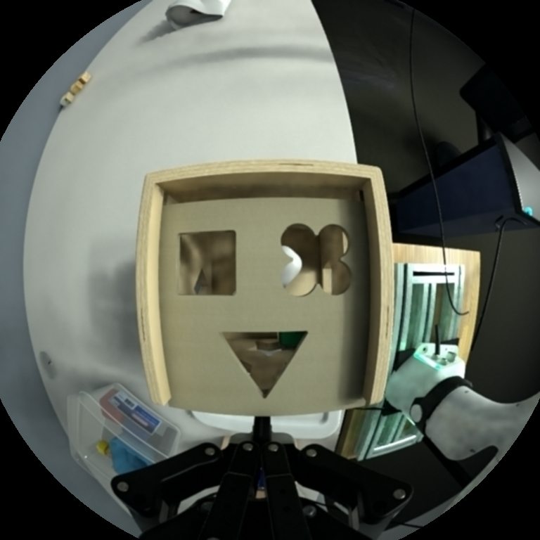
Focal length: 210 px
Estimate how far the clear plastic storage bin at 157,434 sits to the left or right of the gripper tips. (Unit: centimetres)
17 centimetres to the left
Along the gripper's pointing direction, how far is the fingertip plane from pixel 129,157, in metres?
about 0.13 metres
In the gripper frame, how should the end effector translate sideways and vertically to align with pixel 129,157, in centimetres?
23 centimetres to the left, 29 centimetres up
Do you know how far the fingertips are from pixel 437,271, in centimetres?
about 44 centimetres
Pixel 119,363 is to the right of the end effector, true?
nope
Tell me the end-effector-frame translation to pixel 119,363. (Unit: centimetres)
25 centimetres to the left, 6 centimetres down, 13 centimetres forward
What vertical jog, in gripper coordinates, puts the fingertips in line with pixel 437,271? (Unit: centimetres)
10 centimetres up
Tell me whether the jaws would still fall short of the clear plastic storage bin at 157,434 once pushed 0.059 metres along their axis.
yep
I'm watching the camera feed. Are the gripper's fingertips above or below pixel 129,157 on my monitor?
below
